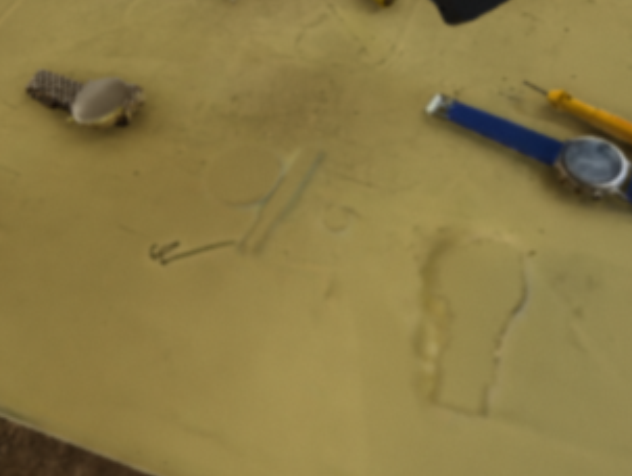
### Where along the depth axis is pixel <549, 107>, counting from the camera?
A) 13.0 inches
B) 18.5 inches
A

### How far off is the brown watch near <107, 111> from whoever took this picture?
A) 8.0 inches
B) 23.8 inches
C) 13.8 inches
C

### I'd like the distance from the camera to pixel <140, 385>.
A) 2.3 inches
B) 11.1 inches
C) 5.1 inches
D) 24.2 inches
B

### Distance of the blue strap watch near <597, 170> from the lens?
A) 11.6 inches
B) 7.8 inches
A

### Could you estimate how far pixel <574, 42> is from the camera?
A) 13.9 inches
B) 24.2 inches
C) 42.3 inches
A

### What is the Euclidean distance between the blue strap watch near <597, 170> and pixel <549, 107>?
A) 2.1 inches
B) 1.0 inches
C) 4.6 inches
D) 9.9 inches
A

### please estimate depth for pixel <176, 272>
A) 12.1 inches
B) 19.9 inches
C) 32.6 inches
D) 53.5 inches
A

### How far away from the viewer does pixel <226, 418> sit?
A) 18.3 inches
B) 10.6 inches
B

